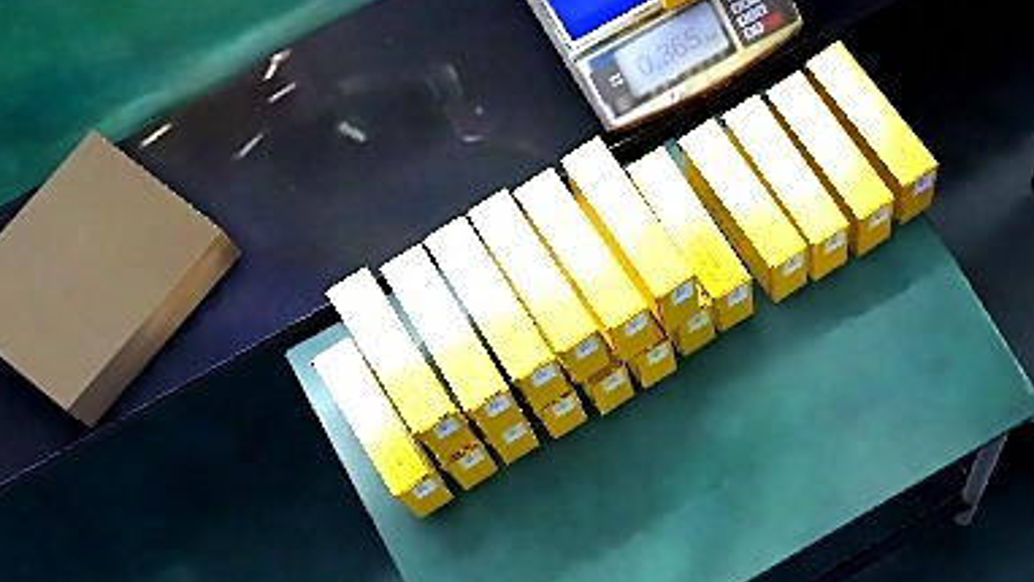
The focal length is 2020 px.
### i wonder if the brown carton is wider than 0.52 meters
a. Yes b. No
b

